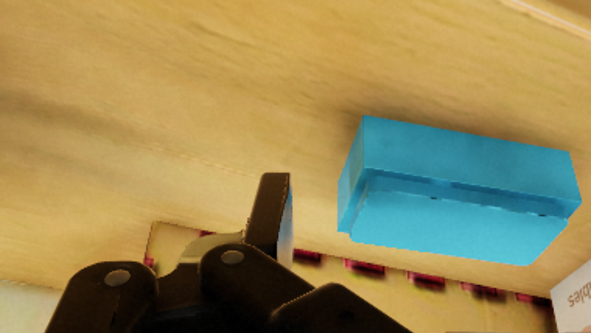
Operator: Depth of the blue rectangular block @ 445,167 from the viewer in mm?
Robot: 172 millimeters.
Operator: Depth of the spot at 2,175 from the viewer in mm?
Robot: 212 millimeters.
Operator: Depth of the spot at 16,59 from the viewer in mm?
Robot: 173 millimeters.
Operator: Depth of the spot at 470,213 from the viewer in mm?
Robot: 172 millimeters.
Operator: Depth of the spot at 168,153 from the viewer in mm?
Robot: 198 millimeters.
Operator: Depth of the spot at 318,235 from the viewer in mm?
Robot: 229 millimeters.
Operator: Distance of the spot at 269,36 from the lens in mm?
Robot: 161 millimeters.
